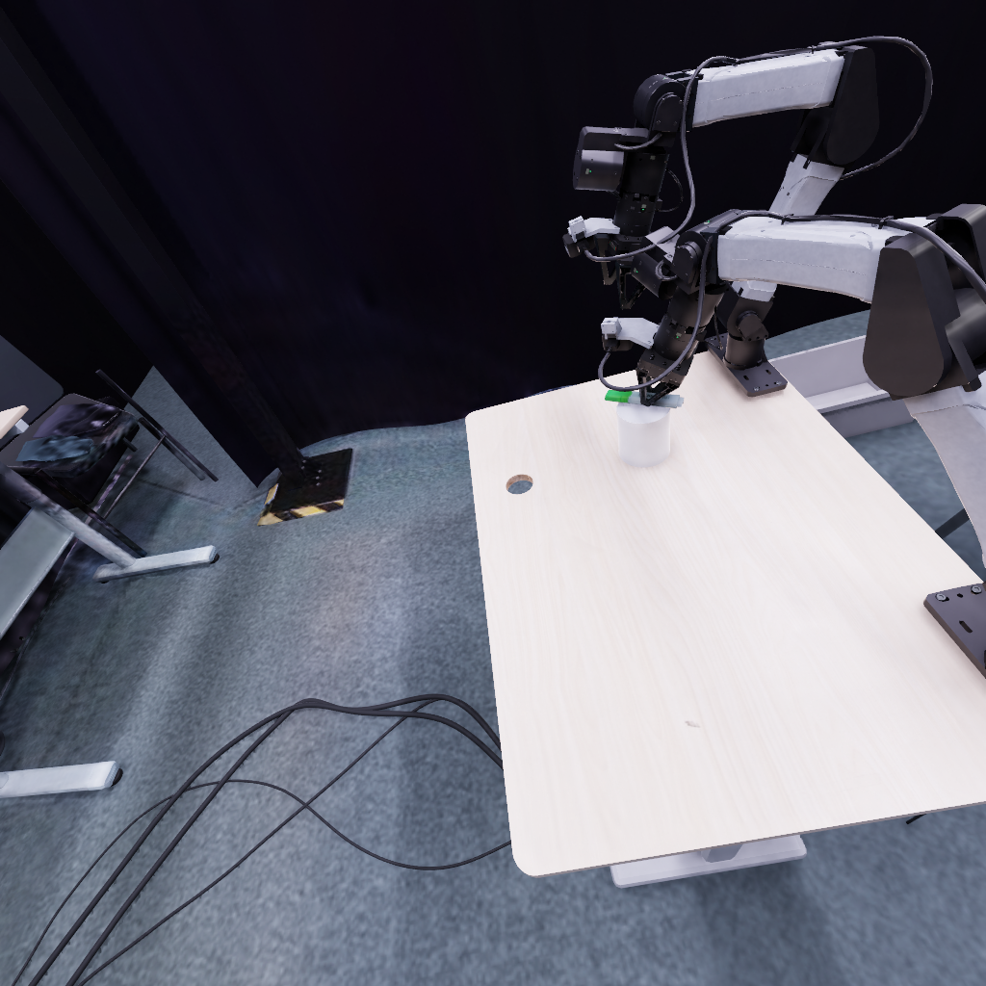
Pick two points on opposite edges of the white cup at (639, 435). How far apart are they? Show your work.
Actual span ~ 8.2 cm
Opposite edges: (618, 435), (669, 435)
Apparent span = 669 - 618 = 51 px
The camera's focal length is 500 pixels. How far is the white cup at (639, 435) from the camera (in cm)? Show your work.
Distance = focal length * actual span / apparent span = 500 * 8.2 / 51 = 80.4 cm
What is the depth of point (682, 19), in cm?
127.1
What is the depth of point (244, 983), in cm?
97.9
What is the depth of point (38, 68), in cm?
117.1
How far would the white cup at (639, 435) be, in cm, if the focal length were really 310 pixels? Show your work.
Distance = focal length * actual span / apparent span = 310 * 8.2 / 51 = 49.8 cm
